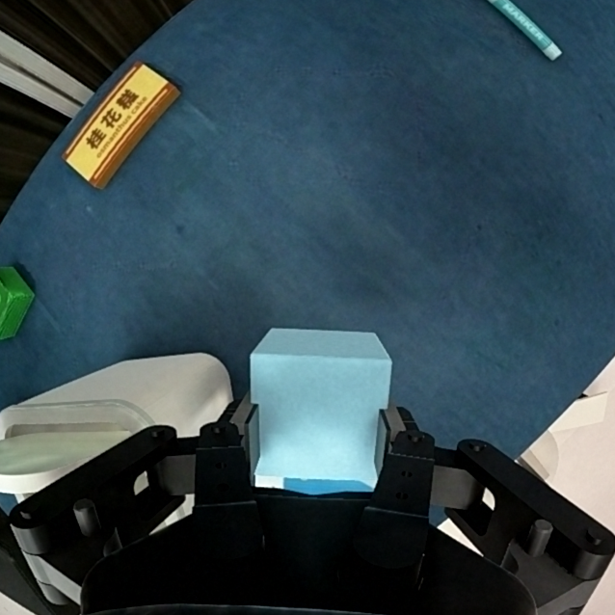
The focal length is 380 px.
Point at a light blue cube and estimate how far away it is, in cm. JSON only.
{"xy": [303, 370], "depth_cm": 13.2}
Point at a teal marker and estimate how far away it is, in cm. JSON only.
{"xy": [524, 27], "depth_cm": 25.6}
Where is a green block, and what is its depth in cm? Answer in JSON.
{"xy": [0, 291], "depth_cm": 27.4}
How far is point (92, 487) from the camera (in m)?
0.07
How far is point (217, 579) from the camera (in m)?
0.05
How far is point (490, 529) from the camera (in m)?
0.09
